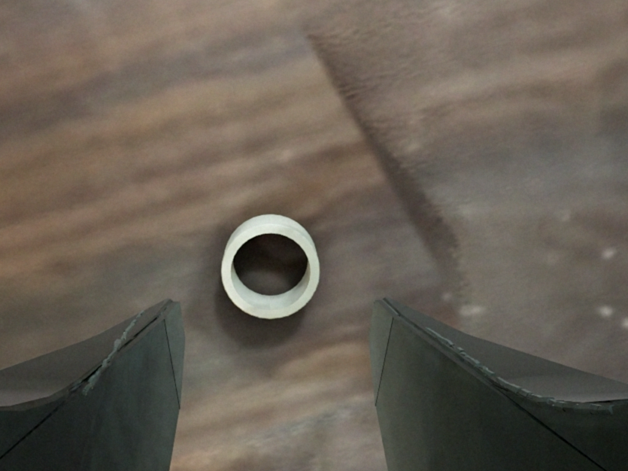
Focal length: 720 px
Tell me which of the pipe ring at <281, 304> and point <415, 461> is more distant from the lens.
the pipe ring at <281, 304>
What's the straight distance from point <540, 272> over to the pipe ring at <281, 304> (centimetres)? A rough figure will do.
around 6 cm
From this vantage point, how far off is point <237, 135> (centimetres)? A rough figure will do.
around 16 cm
